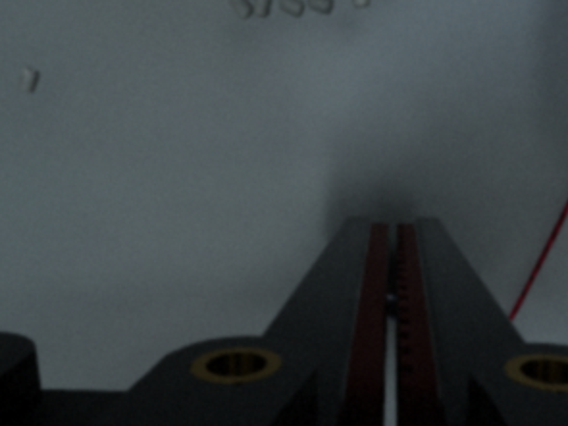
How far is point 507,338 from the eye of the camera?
0.201 ft

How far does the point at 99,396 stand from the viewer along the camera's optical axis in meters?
0.052

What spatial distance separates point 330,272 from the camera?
86 mm

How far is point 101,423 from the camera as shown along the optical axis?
1.50 inches

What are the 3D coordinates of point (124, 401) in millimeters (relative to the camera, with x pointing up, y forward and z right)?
(-11, 41, -9)

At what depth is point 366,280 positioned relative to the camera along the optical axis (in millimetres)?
85

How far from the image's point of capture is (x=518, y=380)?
0.041m

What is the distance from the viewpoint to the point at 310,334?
64 mm

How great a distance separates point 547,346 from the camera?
47 mm

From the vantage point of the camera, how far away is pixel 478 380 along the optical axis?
0.041 meters
